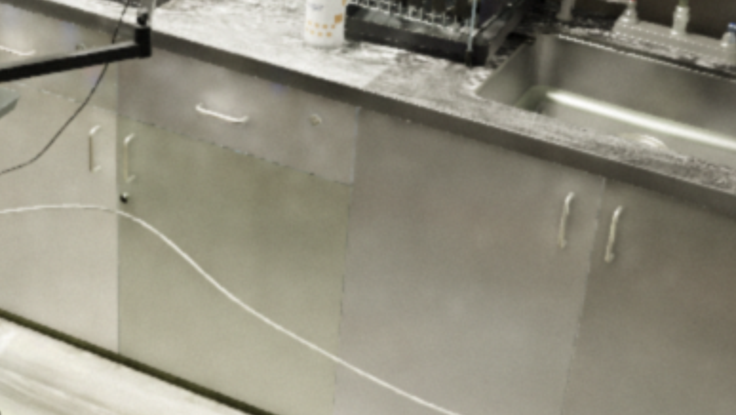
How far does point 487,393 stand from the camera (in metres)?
2.850

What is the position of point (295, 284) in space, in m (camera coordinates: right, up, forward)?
(-0.142, -0.152, 2.942)

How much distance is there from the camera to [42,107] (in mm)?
3034

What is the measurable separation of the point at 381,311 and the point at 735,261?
2.323 ft

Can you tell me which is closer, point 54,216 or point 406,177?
point 406,177

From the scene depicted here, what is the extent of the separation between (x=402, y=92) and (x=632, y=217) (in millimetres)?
463

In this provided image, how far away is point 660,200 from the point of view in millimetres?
2511

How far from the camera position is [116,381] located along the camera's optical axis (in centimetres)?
319.7

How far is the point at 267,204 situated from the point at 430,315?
381 mm

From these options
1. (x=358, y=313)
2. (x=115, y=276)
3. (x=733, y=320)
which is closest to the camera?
(x=733, y=320)

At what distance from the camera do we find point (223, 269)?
118.45 inches

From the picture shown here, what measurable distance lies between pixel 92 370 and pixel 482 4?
1.183m

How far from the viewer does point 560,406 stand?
2788mm

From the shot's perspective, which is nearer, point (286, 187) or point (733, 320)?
point (733, 320)

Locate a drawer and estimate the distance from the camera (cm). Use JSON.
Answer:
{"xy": [301, 117], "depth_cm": 276.1}

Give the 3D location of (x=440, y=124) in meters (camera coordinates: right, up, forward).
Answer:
(0.127, 0.145, 2.623)

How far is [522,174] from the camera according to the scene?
260.7cm

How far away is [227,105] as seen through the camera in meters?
2.825
